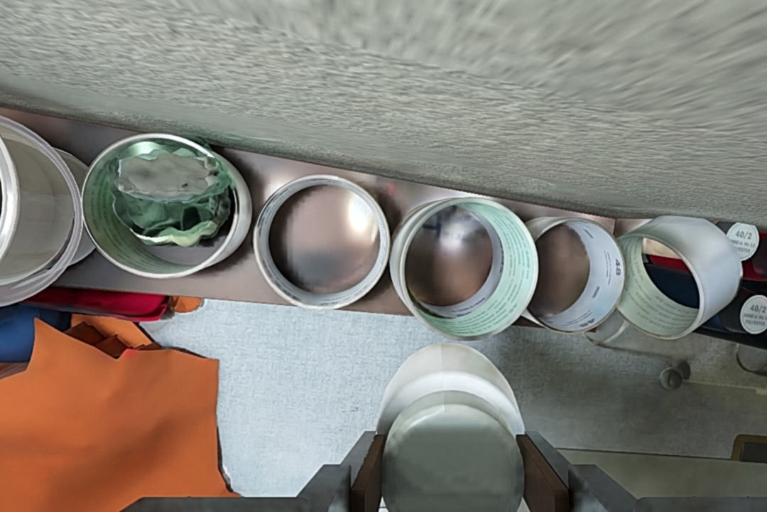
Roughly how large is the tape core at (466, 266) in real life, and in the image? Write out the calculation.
True size ≈ 8.4 cm
Opposite edges: (422, 207), (510, 324)
Size in the image = √((510 − 422)² + (324 − 207)²) = 146 px
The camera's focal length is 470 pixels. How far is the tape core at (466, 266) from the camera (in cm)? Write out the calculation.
Distance = focal length × true size / size in the image = 470 × 8.4 / 146 = 27.0 cm
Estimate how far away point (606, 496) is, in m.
0.082
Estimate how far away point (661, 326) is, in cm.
35.9
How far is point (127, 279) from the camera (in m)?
0.308
